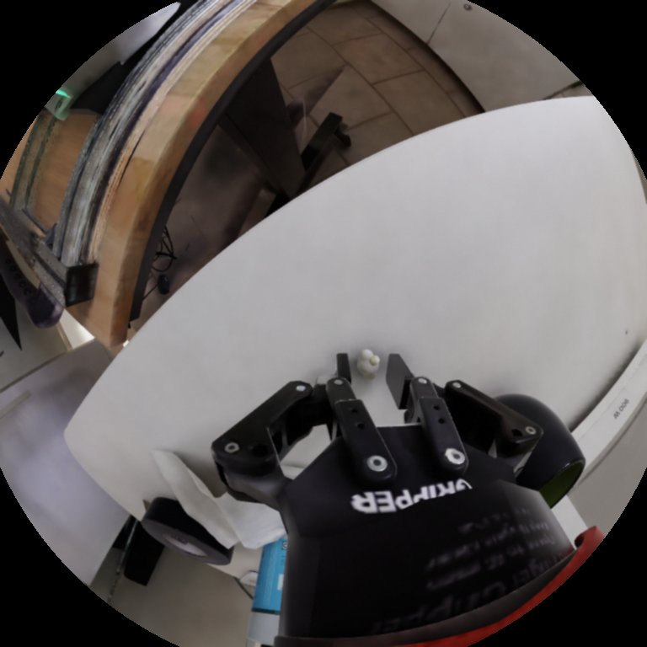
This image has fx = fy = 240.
In terms of distance to the camera, between the white paper towel at <243, 521> and the surface at <130, 227> the larger belongs to the white paper towel at <243, 521>.
Seen from the camera, the surface at <526, 312> lies at a depth of 16.1 cm.
The camera sees the surface at <315, 137> at a depth of 63.1 cm.
The surface at <157, 538> and the surface at <442, 86> differ in depth, and the closer of them is the surface at <157, 538>.
